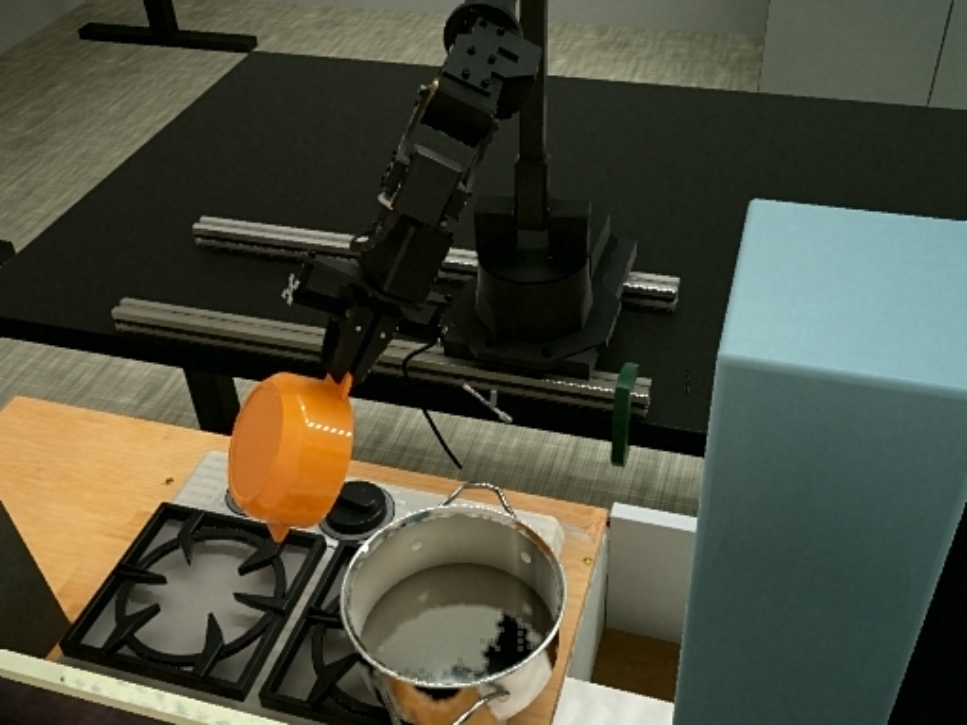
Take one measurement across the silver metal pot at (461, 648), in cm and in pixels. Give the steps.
Physical size ≈ 14.0 cm
Edges: (360, 668), (560, 560)
Apparent size = √((560 - 360)² + (668 - 560)²) = 227 px
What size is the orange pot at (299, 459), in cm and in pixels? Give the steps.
Physical size ≈ 9.1 cm
Edges: (289, 373), (289, 528)
Apparent size = 528 - 373 = 155 px
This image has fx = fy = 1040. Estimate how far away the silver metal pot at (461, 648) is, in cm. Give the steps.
Distance = focal length · physical size / apparent size = 1040 · 14.0 / 227 = 64.1 cm
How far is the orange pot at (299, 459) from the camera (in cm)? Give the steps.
Distance = focal length · physical size / apparent size = 1040 · 9.1 / 155 = 61.1 cm
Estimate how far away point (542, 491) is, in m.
1.83
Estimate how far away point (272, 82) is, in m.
1.53
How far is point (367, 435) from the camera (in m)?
1.96
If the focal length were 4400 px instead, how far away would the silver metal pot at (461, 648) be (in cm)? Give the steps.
Distance = focal length · physical size / apparent size = 4400 · 14.0 / 227 = 271.4 cm
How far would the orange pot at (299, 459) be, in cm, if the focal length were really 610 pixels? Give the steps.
Distance = focal length · physical size / apparent size = 610 · 9.1 / 155 = 35.8 cm
